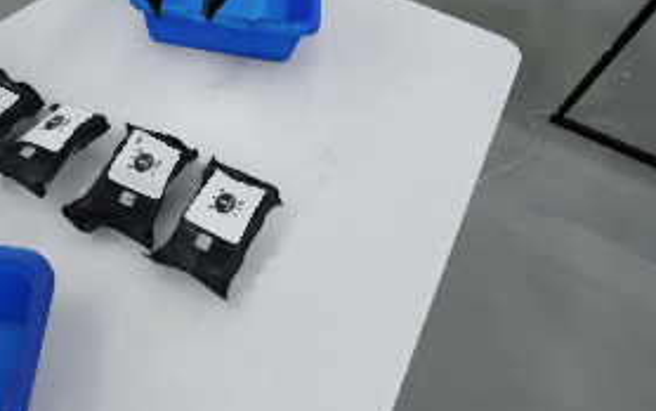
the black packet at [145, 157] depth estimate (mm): 495
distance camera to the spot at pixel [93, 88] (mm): 576
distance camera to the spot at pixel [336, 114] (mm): 661
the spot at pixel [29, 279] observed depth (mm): 378
